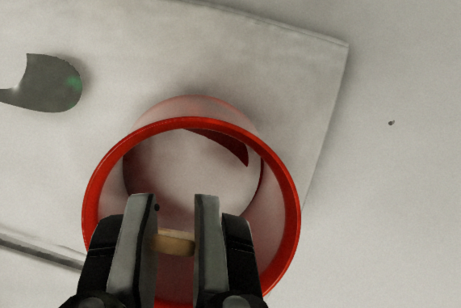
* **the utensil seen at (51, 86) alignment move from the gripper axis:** 0.071 metres to the left, then 0.021 metres down
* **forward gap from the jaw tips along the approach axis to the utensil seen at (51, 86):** 0.152 metres
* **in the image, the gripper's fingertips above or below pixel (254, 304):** above
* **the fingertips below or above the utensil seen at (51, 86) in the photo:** below
